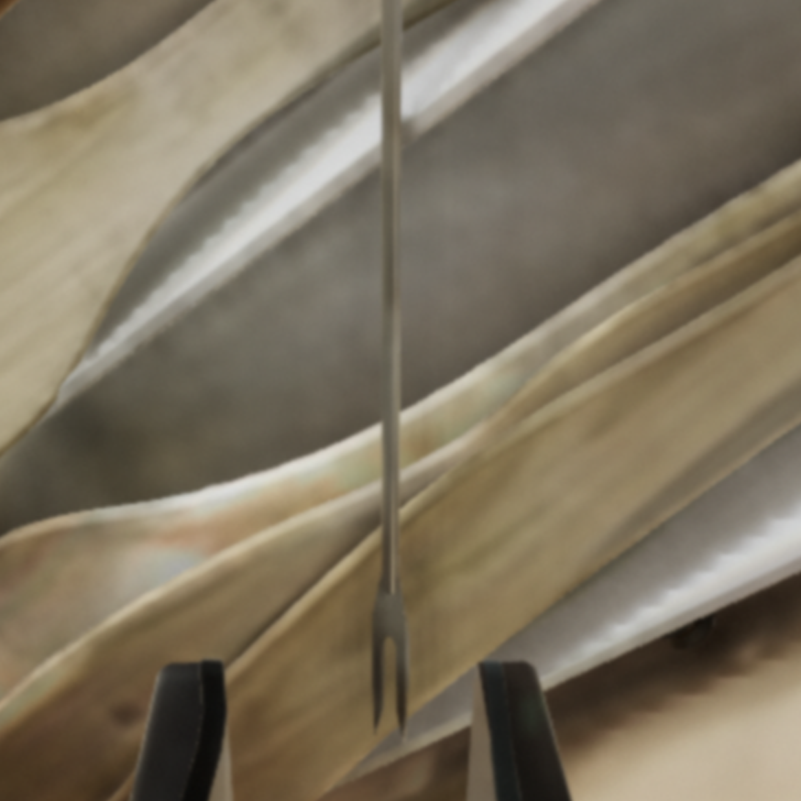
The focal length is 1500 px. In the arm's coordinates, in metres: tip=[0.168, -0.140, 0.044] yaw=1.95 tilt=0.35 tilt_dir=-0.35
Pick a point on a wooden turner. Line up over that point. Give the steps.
Wooden turner: at (513, 540)
Spot straight below the gripper: (514, 178)
Gap right in the picture ≈ 0.010 m
Gap up in the picture ≈ -0.045 m
Picture right, in the arm's axes = (cos(yaw), sin(yaw)) = (cos(1.95), sin(1.95)) = (-0.370, 0.929)
Picture up, in the arm's axes = (-sin(yaw), cos(yaw)) = (-0.929, -0.370)
Move = gap right × picture right + gap up × picture up = 0.010 × (-0.370, 0.929) + (-0.045) × (-0.929, -0.370) = (0.038, 0.026) m
Target = tip + move = (0.168, -0.140) + (0.038, 0.026) = (0.206, -0.114) m
Distance to move = √(0.038² + 0.026²) = 0.046 m
Lined up before moving (within 0.02 m)? 0.046 ≥ 0.02, so no
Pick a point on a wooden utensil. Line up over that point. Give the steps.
Wooden utensil: at (51, 262)
Spot straight below the gripper: (514, 178)
Gap right in the picture ≈ -0.074 m
Gap up in the picture ≈ -0.006 m
Picture right, in the arm's axes = (cos(yaw), sin(yaw)) = (cos(1.95), sin(1.95)) = (-0.370, 0.929)
Picture up, in the arm's axes = (-sin(yaw), cos(yaw)) = (-0.929, -0.370)
Move = gap right × picture right + gap up × picture up = -0.074 × (-0.370, 0.929) + (-0.006) × (-0.929, -0.370) = (0.033, -0.067) m
Target = tip + move = (0.168, -0.140) + (0.033, -0.067) = (0.201, -0.207) m
Distance to move = √(0.033² + (-0.067)²) = 0.075 m
Lined up before moving (within 0.02 m)? 0.075 ≥ 0.02, so no
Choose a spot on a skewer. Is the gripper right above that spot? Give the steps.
Skewer: at (390, 626)
Spot straight below the gripper: (514, 178)
Gap right in the picture ≈ -0.008 m
Gap up in the picture ≈ -0.055 m
Picture right, in the arm's axes = (cos(yaw), sin(yaw)) = (cos(1.95), sin(1.95)) = (-0.370, 0.929)
Picture up, in the arm's axes = (-sin(yaw), cos(yaw)) = (-0.929, -0.370)
Move = gap right × picture right + gap up × picture up = -0.008 × (-0.370, 0.929) + (-0.055) × (-0.929, -0.370) = (0.054, 0.013) m
Target = tip + move = (0.168, -0.140) + (0.054, 0.013) = (0.222, -0.127) m
Distance to move = √(0.054² + 0.013²) = 0.056 m
Lined up (within 0.02 m)? 0.056 ≥ 0.02, so no
